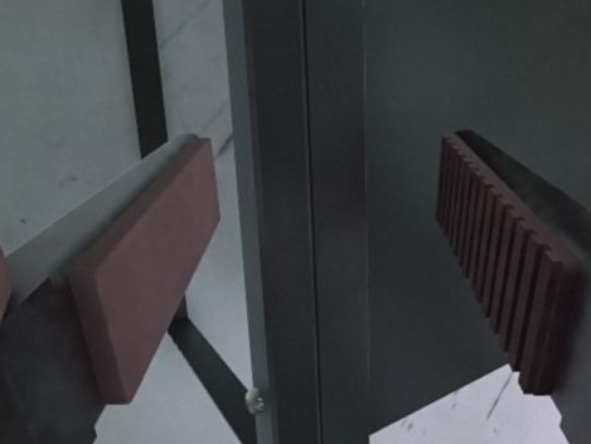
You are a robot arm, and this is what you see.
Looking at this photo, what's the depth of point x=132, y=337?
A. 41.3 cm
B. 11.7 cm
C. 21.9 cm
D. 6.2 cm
D.
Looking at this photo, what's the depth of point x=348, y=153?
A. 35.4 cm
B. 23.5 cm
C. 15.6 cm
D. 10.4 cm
D.
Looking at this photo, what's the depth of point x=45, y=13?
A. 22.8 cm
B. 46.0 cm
A.
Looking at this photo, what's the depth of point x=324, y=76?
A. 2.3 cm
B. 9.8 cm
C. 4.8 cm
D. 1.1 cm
B.
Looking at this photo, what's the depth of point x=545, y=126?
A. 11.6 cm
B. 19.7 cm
B.
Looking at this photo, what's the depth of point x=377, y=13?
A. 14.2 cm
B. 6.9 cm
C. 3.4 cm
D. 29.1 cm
A.
